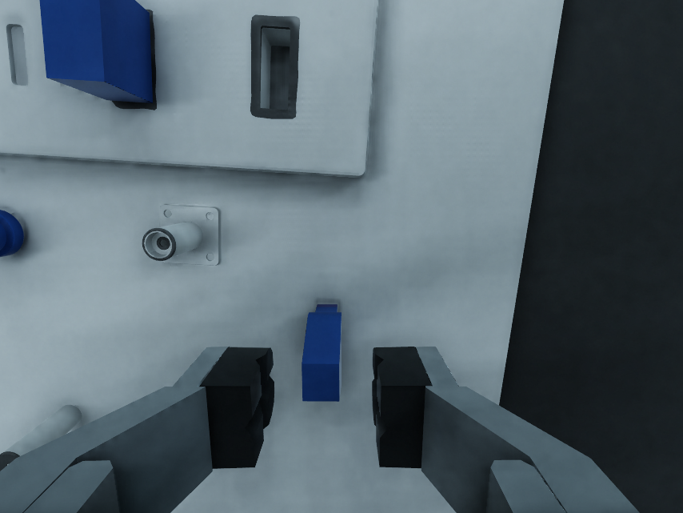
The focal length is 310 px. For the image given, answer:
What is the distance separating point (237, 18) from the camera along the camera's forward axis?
0.074 metres

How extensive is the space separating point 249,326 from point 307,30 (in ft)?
0.279

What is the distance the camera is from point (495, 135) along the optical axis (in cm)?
8.7

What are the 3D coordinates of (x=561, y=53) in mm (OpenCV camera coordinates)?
(65, -60, 87)

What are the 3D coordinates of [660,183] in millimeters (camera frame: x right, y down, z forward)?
(100, -23, 95)

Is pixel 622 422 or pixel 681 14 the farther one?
pixel 622 422

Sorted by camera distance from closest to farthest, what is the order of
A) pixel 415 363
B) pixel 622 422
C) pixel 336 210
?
pixel 415 363 < pixel 336 210 < pixel 622 422

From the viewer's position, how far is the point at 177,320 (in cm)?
10.1

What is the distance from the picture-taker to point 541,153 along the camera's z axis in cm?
9.4

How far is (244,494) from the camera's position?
0.376ft

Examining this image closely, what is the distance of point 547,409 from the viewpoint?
0.113 m

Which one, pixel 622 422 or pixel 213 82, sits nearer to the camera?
pixel 213 82

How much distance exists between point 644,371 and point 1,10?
21.7 centimetres

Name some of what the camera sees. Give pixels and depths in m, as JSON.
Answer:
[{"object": "small blue block", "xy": [324, 369], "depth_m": 0.074}]

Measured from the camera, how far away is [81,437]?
0.046 meters

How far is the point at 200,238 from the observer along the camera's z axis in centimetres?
9.1

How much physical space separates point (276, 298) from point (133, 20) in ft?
0.255

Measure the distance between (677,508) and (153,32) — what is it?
23.4 cm
